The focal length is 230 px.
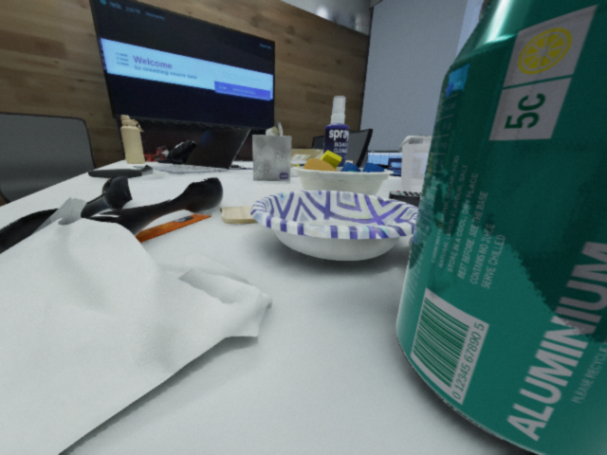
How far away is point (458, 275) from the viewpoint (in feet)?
0.209

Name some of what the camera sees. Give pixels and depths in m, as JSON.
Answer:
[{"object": "beige water bottle", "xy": [134, 156], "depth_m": 1.251}, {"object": "black laptop", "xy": [218, 157], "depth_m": 0.994}, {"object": "grey tissue box", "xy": [269, 160], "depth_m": 0.670}]

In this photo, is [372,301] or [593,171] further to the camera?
[372,301]

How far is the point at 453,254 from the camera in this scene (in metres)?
0.064

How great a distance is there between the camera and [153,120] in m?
1.637

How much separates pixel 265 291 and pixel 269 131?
687mm

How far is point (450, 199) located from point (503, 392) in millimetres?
51

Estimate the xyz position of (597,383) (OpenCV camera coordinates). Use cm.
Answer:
(6.3, 3.4, 5.2)

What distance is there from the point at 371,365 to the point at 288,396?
35 mm

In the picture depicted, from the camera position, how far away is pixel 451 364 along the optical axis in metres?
0.068

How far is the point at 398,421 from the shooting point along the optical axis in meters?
0.073

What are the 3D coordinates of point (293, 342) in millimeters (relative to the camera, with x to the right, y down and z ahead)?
(-6, 51, 100)

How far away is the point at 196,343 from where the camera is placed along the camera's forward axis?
85mm

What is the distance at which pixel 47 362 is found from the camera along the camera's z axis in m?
0.076

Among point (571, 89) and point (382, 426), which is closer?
point (571, 89)

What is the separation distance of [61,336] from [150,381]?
42 mm

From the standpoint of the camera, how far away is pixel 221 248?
192 millimetres

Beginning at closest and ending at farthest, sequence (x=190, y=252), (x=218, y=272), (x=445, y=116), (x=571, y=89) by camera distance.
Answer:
1. (x=571, y=89)
2. (x=445, y=116)
3. (x=218, y=272)
4. (x=190, y=252)
